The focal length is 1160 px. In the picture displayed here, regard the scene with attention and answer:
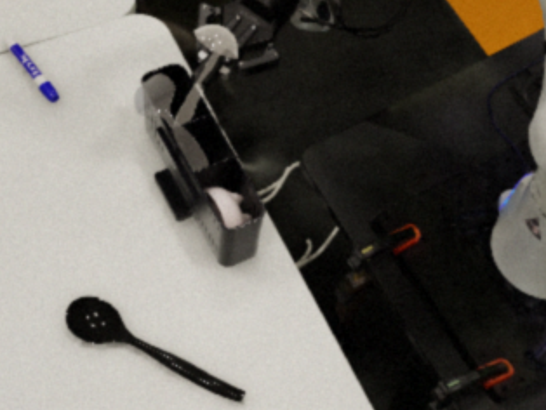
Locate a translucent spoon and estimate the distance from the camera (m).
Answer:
[219, 40], 1.423 m

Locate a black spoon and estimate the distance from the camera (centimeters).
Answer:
(89,325), 147.8 centimeters

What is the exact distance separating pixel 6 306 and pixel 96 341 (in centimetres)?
12.6

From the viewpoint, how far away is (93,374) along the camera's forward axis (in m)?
1.451

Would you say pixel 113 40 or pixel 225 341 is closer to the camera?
pixel 225 341

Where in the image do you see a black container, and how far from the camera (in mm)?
(181, 204), 1560 mm

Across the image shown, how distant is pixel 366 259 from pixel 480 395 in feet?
0.722

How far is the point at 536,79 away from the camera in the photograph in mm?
1640

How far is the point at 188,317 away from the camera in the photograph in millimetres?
1496

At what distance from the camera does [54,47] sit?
1.692m

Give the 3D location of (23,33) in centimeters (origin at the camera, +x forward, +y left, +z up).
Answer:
(170.2, 36.0, 24.9)

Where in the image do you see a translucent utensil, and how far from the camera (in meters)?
(148, 105), 1.486 meters

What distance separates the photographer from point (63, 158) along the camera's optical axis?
1600 mm

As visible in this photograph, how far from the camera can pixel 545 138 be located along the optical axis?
1.127 metres

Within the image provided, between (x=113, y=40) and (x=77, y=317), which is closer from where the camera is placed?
(x=77, y=317)

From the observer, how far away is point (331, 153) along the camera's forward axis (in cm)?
158.6

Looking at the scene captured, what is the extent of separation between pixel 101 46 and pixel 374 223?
49.1cm

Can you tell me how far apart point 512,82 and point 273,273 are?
18.04 inches

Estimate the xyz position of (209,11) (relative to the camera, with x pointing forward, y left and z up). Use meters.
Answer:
(1.513, 0.082, 0.253)

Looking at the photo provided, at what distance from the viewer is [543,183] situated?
130.5 cm
